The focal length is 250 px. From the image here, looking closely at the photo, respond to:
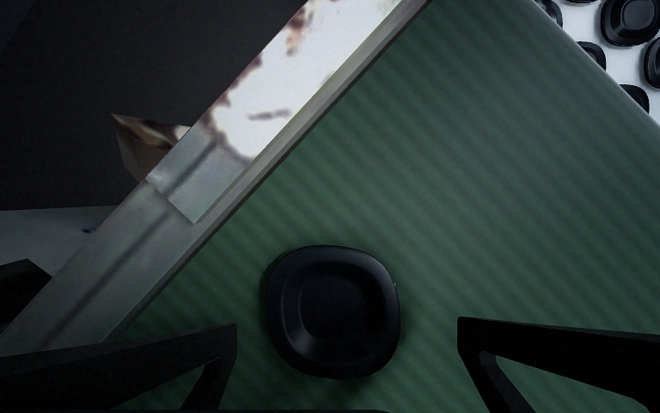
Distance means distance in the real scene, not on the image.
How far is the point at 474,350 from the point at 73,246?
98.7cm

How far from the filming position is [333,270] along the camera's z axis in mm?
118

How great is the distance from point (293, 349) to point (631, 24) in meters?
0.488

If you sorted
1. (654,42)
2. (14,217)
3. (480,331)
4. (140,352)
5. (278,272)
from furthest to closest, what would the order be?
(14,217)
(654,42)
(278,272)
(480,331)
(140,352)

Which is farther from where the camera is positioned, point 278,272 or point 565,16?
point 565,16

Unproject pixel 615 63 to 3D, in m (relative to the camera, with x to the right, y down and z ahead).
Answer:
(0.352, -0.176, 0.305)

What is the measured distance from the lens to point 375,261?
0.114m

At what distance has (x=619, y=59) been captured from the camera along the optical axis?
305mm

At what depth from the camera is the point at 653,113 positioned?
309 mm

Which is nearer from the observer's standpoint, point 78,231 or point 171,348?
point 171,348

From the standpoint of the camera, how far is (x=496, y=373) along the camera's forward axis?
82 millimetres

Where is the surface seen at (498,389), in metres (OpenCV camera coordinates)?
(0.053, 0.057, 0.077)

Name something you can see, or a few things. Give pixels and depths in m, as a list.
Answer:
- black rounded disc (342,338): 0.120 m

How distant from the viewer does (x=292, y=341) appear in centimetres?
11.6

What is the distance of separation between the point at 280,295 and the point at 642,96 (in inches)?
18.56

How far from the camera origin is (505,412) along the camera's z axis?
0.241ft

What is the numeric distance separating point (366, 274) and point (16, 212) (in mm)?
1087

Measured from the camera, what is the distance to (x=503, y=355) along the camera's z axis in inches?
2.93
